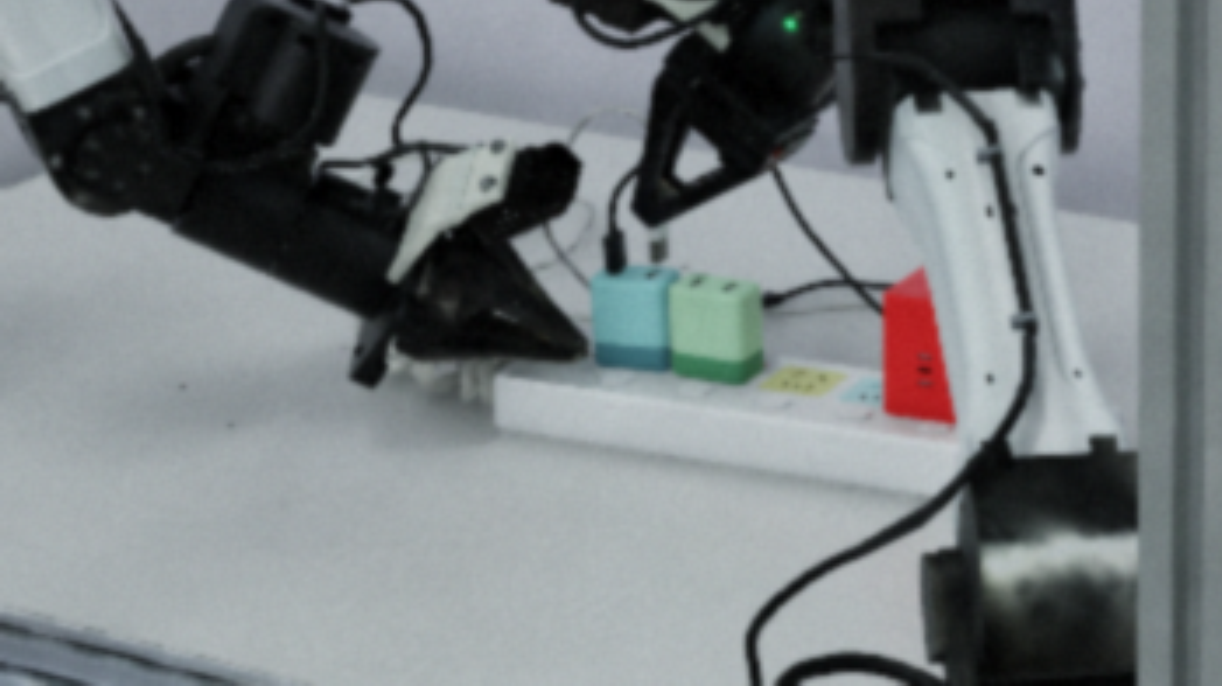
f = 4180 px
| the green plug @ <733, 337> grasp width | 0.04 m. |
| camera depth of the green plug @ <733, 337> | 1.98 m. |
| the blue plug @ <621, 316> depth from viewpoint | 2.00 m. |
